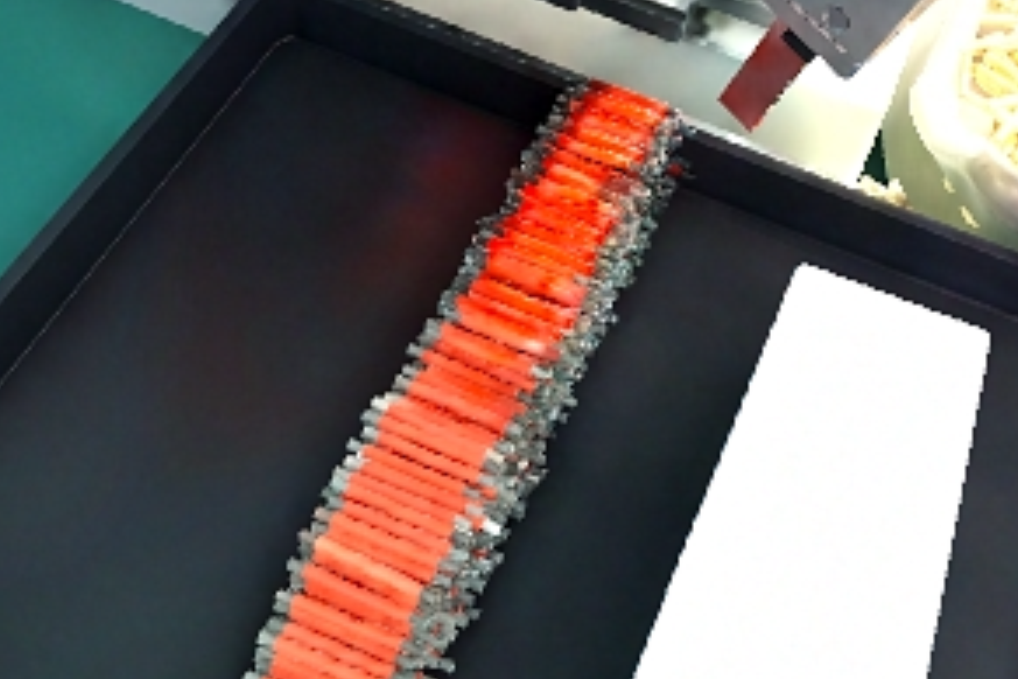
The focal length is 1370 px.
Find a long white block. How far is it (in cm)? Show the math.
Location: (844, 624)
Edge pixels: (696, 518), (937, 611)
Apparent size = √((937 − 696)² + (611 − 518)²) = 258 px
True size ≈ 6.7 cm
Depth = focal length × true size ÷ apparent size = 1370 × 6.7 ÷ 258 = 35.6 cm
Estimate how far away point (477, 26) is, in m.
0.527
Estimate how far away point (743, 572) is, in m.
0.354
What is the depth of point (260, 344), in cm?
43.4
